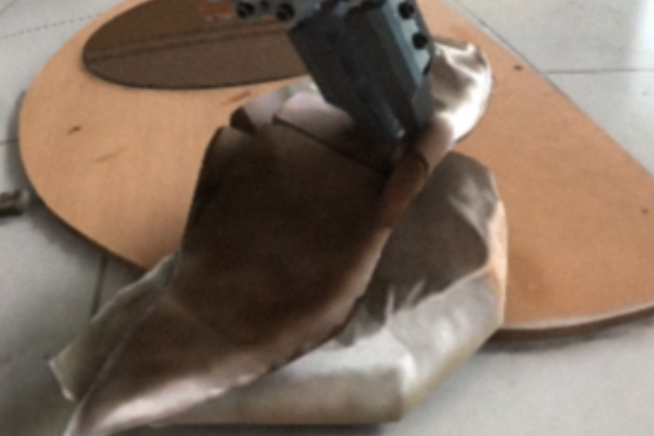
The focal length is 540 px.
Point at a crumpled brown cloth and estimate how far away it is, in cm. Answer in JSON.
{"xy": [369, 228], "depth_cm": 16.0}
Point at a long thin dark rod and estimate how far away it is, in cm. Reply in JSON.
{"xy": [8, 203], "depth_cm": 29.1}
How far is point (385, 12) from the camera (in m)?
0.13
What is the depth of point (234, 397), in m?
0.17
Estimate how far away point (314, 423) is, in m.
0.18
